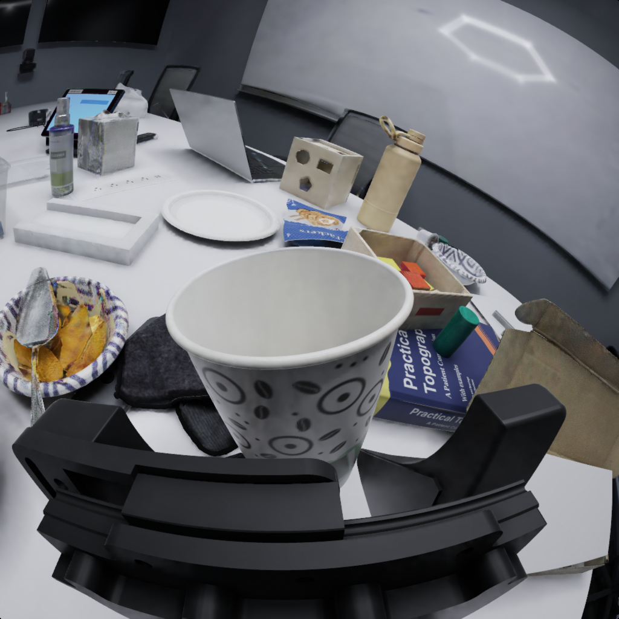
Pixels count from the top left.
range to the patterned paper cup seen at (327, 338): 159 mm.
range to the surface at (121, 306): 245 mm.
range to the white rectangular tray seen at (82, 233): 323 mm.
